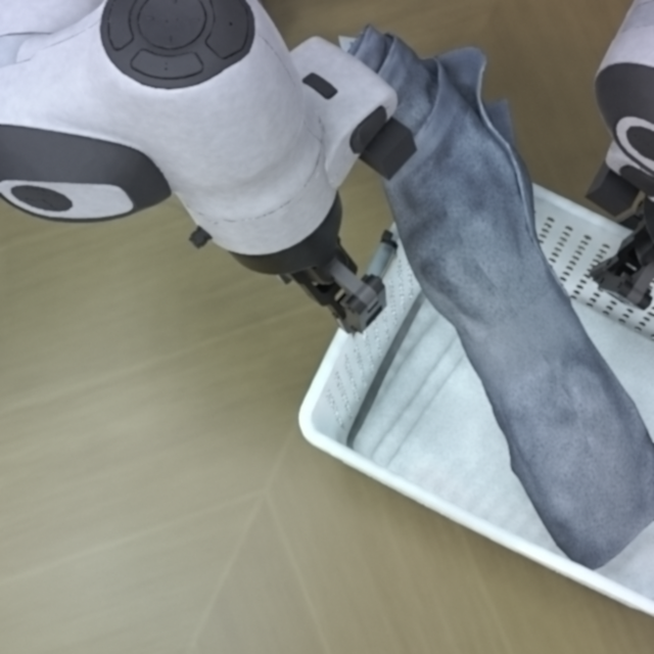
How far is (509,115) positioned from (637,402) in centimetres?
26.9

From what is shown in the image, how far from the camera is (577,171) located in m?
1.358

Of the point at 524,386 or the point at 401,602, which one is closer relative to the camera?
the point at 524,386

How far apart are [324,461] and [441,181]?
331mm

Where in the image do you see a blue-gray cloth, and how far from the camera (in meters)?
(516, 304), 1.054 meters

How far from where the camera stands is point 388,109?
845 mm

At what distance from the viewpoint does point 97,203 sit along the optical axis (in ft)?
2.510

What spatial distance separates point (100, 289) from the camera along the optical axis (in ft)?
4.372

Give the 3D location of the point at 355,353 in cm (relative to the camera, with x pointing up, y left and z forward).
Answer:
(-2.0, -2.2, 116.7)

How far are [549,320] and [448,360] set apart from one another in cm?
20.0

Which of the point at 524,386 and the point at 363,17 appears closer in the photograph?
the point at 524,386

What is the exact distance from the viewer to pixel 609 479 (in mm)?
1109

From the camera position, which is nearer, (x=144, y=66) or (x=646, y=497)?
(x=144, y=66)

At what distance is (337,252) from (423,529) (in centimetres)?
45.4

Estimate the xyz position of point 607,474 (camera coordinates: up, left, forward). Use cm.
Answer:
(-10.9, -20.7, 110.7)

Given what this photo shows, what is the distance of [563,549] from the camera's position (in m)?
1.138

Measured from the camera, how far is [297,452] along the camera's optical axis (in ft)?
4.265

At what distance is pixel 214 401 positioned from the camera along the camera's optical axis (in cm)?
131.0
